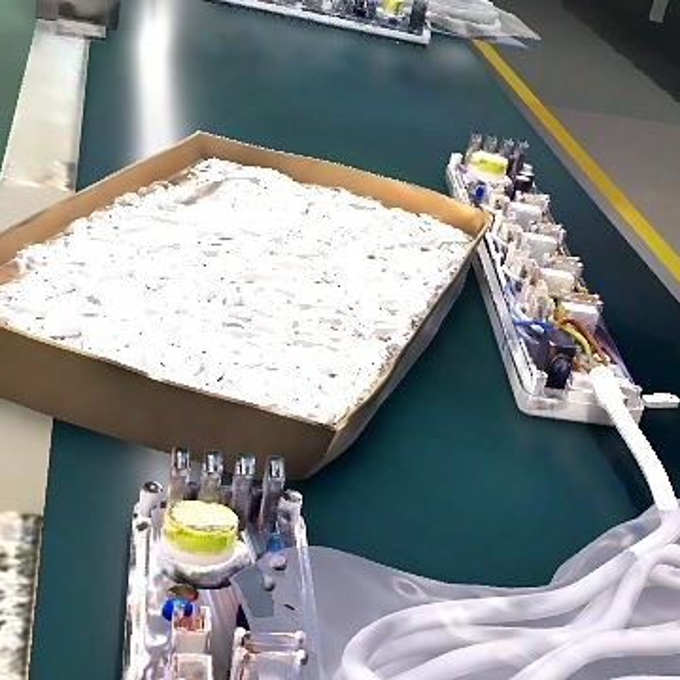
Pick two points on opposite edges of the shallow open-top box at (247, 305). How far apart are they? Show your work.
Actual span ≈ 20.3 cm
Opposite edges: (1, 232), (417, 356)
Span in pixels = √((417 − 1)² + (356 − 232)²) = 434 px
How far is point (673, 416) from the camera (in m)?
0.668
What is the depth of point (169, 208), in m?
0.711
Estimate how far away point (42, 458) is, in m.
0.516
